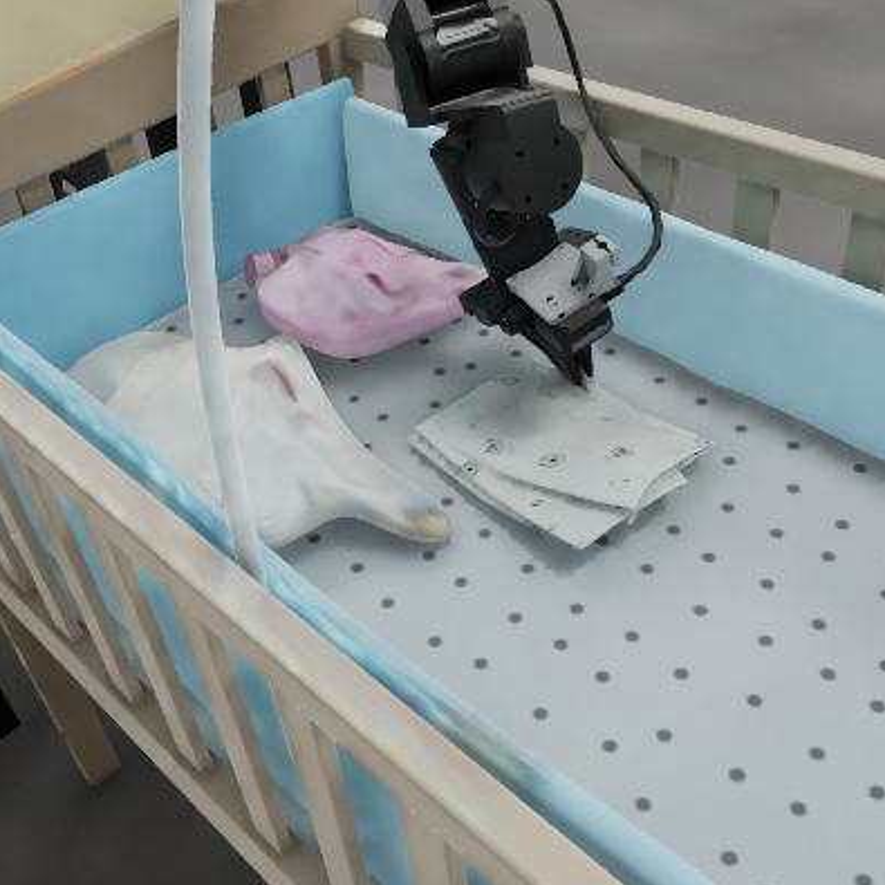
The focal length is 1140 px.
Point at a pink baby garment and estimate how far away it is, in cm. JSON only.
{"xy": [402, 294], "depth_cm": 94.0}
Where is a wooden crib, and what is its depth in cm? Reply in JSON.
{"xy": [446, 787], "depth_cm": 44.4}
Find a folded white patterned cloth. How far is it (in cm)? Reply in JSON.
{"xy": [552, 453], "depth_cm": 80.8}
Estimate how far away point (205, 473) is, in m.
0.815
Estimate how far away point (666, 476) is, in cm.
77.4
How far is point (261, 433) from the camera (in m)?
0.825
